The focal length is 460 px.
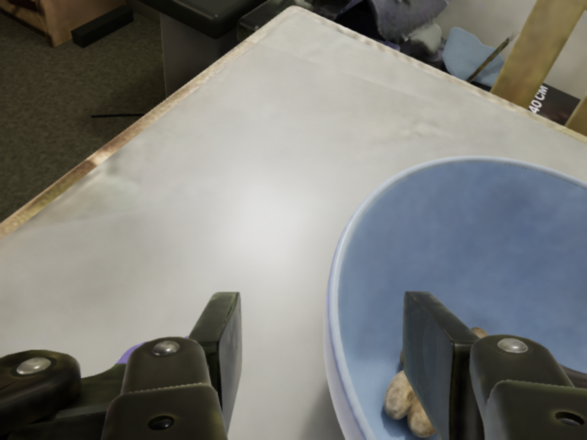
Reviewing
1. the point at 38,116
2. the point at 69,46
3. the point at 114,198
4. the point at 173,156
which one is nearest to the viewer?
the point at 114,198

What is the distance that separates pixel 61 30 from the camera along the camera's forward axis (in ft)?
4.792

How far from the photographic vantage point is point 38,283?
7.92 inches

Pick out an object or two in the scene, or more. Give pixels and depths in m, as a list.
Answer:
- thin dark rod (507,43): 0.920 m

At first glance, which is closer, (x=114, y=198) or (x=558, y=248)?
(x=558, y=248)

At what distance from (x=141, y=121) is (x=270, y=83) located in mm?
93

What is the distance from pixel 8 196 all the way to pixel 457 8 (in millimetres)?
1175

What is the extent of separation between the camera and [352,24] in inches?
36.26

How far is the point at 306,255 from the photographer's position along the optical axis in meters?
0.233

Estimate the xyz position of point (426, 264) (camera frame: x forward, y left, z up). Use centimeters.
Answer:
(21.1, -6.1, -2.1)

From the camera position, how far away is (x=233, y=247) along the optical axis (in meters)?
0.229

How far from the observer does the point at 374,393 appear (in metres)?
0.185

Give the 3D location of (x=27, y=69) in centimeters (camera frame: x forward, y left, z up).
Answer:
(138.8, 80.8, 45.8)

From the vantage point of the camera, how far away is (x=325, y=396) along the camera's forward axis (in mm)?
192

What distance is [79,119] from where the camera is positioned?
1297 mm

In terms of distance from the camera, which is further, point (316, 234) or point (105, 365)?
point (316, 234)

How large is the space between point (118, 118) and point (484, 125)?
3.967ft

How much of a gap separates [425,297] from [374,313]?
92 millimetres
